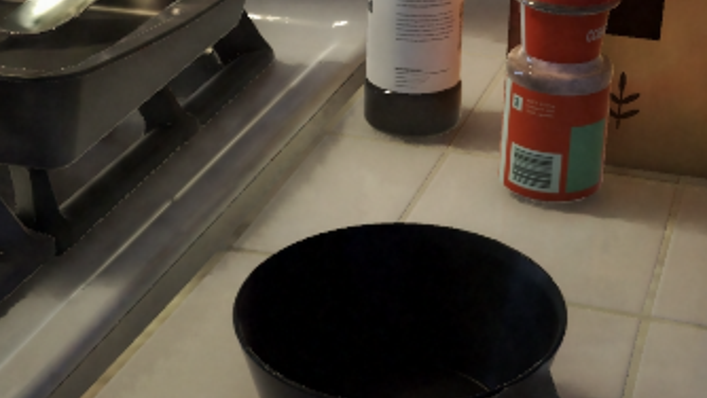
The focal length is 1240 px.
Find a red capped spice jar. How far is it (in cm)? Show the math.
Pixel: (538, 70)
Endpoints: (504, 91), (609, 99)
Apparent size = sqrt((609 - 504)^2 + (99 - 91)^2) = 105 px
Real size: about 4.4 cm
Depth = focal length * real size / apparent size = 1240 * 4.4 / 105 = 52.0 cm
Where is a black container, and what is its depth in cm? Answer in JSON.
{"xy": [333, 318], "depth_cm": 40.1}
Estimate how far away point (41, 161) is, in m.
0.465
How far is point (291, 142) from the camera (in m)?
0.586
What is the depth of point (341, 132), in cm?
57.5
